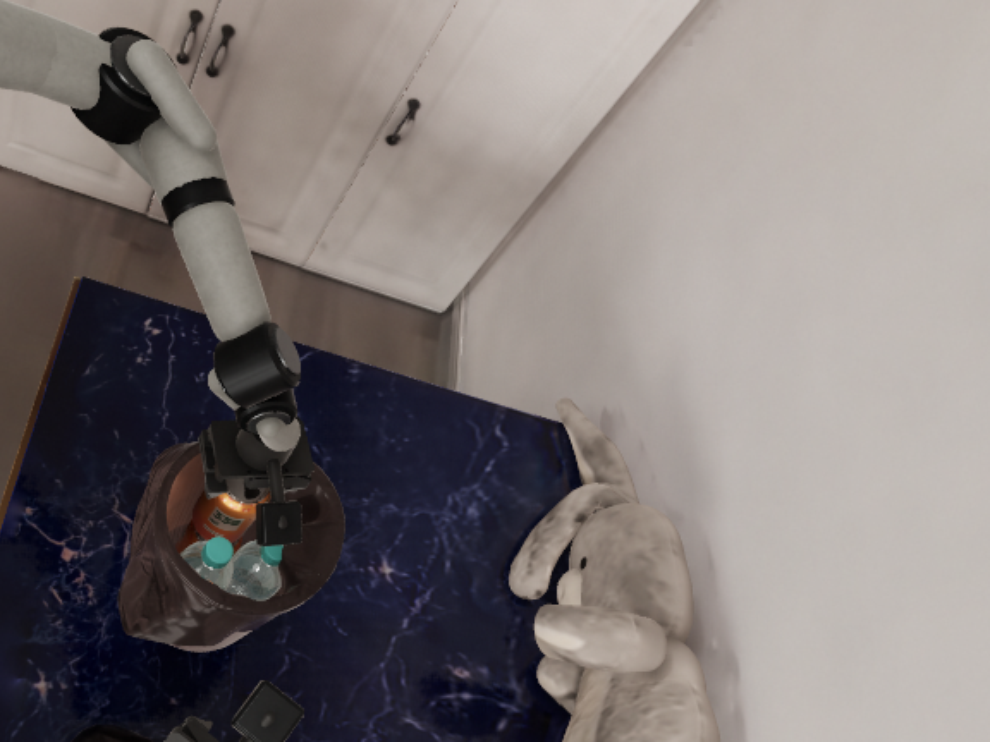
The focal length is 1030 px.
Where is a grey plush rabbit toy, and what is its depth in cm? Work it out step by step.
Position in the image: (647, 586)
Edge pixels: (514, 593), (686, 561)
Size in pixels = sqrt((686 - 514)^2 + (593 - 561)^2) = 175 px
True size: about 24.1 cm
Distance = focal length * true size / size in pixels = 1030 * 24.1 / 175 = 141.8 cm
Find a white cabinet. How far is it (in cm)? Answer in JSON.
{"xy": [502, 98], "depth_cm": 209.1}
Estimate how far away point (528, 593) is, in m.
1.443
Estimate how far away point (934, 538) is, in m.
1.086
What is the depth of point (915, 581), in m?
1.093
